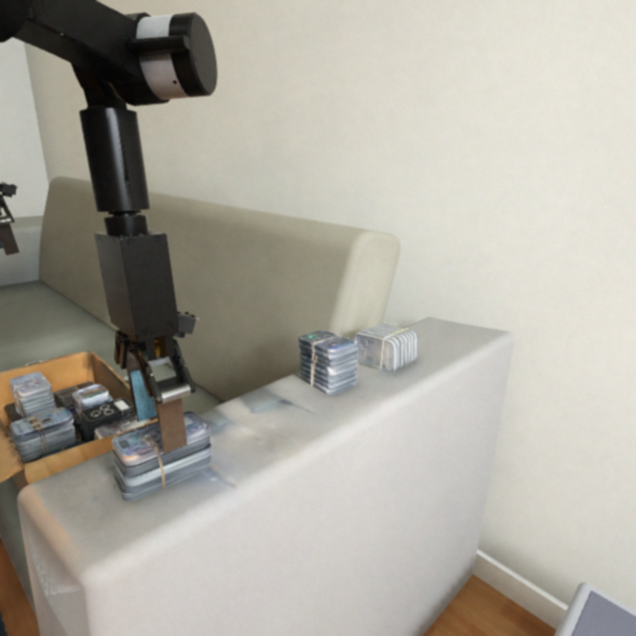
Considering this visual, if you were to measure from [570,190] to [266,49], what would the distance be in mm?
892

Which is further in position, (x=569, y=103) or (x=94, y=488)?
(x=569, y=103)

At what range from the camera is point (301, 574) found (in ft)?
1.856

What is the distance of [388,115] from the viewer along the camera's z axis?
3.340 feet

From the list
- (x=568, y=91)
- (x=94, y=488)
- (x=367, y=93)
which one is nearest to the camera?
(x=94, y=488)

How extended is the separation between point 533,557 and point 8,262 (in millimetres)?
2134

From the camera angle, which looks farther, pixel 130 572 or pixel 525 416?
pixel 525 416

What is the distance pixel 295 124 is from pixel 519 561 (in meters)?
1.233

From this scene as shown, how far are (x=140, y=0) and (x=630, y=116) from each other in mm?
1648

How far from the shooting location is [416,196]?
3.329 ft

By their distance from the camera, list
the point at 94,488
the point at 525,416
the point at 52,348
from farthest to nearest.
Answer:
the point at 52,348, the point at 525,416, the point at 94,488

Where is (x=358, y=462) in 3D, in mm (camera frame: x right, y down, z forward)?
(53, 191, 591)

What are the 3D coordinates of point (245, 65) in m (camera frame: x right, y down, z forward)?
(-0.209, -0.734, 1.301)

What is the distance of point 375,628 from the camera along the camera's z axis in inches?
30.22

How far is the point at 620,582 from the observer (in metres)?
0.899

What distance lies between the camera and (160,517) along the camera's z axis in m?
0.422

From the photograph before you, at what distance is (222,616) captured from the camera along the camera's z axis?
47.9 centimetres

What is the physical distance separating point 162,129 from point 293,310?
1190mm

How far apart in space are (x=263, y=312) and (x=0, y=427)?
1.645 feet

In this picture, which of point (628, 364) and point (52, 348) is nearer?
point (628, 364)

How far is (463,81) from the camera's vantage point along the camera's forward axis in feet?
2.902

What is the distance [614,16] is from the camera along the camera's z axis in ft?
2.301

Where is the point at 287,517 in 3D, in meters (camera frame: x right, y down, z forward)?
(-0.035, 0.229, 0.515)
